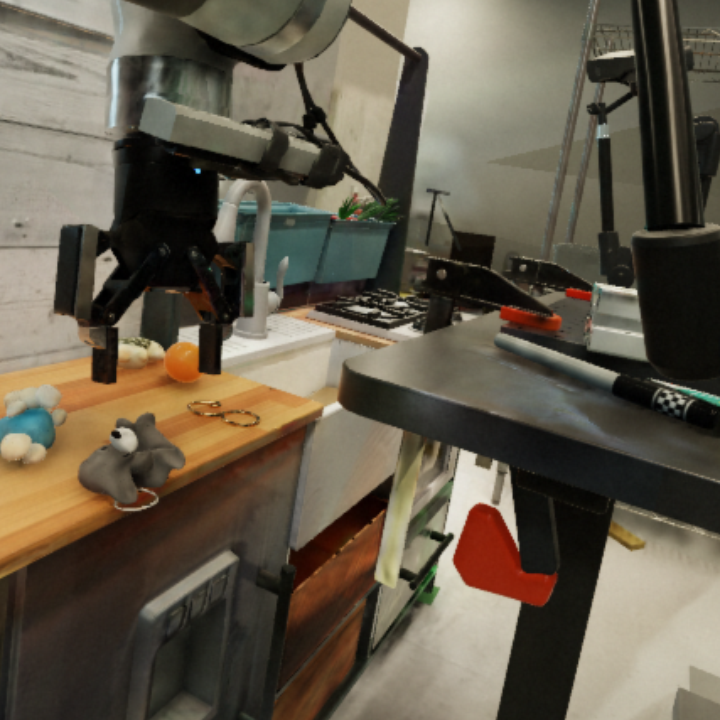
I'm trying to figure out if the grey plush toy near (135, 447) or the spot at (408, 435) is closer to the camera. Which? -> The nearer to the camera, of the grey plush toy near (135, 447) and the spot at (408, 435), is the grey plush toy near (135, 447).
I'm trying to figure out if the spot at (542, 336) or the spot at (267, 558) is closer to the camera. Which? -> The nearer to the camera, of the spot at (542, 336) and the spot at (267, 558), is the spot at (542, 336).
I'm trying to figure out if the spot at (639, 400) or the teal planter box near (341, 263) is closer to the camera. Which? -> The nearer to the camera, of the spot at (639, 400) and the teal planter box near (341, 263), is the spot at (639, 400).
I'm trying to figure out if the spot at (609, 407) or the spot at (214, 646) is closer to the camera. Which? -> The nearer to the camera, of the spot at (609, 407) and the spot at (214, 646), is the spot at (609, 407).
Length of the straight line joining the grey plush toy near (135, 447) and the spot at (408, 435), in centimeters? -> Between the grey plush toy near (135, 447) and the spot at (408, 435), the distance is 20.0 cm.
